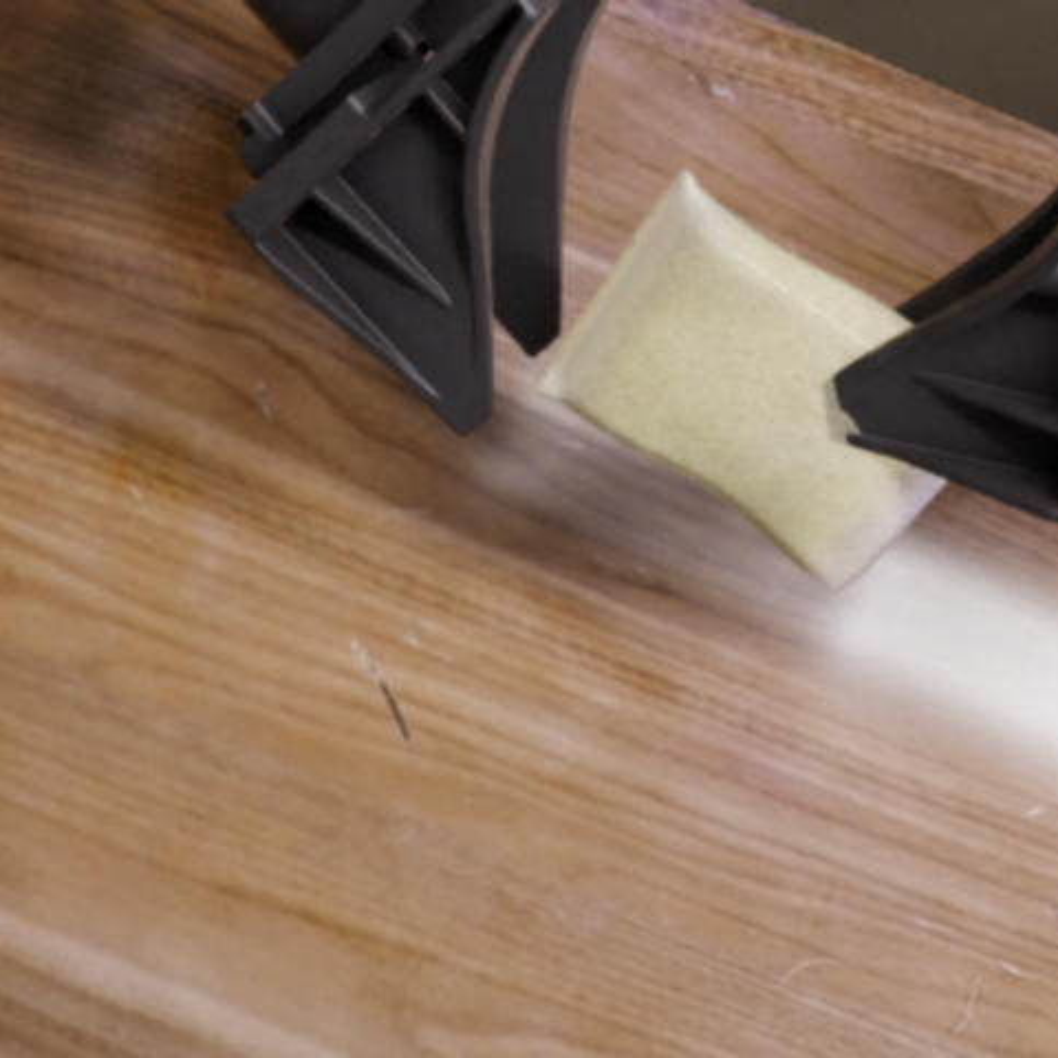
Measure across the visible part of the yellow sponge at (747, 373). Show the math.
Actual size ~ 10.6 cm
Edge pixels: (603, 276), (933, 498)
Size in the image = sqrt((933 - 603)**2 + (498 - 276)**2) = 398 px
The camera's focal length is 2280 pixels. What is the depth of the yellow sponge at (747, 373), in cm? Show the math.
Depth = focal length * actual size / size in the image = 2280 * 10.6 / 398 = 60.7 cm
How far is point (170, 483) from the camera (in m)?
0.776
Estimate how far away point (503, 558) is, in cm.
77.9
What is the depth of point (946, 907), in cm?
77.2
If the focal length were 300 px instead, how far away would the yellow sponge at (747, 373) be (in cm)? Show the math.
Depth = focal length * actual size / size in the image = 300 * 10.6 / 398 = 8.0 cm
